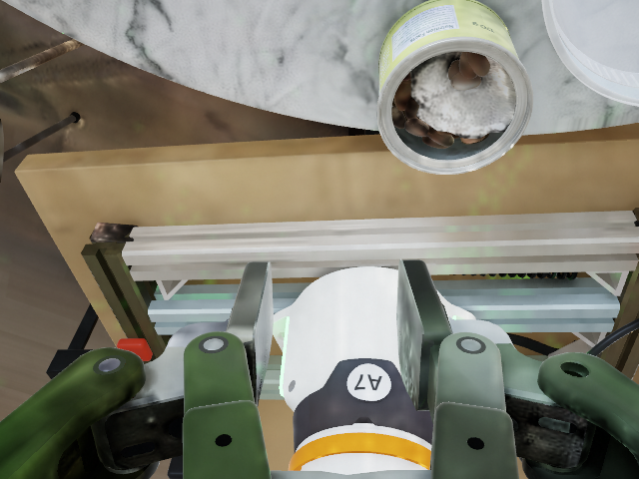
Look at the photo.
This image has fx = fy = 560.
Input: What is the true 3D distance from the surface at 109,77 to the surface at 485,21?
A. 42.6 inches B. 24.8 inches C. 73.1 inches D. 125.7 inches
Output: A. 42.6 inches
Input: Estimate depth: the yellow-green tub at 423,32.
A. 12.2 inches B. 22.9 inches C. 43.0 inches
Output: A. 12.2 inches
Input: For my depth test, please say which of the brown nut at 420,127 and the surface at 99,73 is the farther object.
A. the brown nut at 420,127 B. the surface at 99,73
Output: B. the surface at 99,73
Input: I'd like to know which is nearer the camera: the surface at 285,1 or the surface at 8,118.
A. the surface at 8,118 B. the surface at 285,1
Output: B. the surface at 285,1
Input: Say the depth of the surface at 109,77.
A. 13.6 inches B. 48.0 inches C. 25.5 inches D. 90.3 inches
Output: B. 48.0 inches
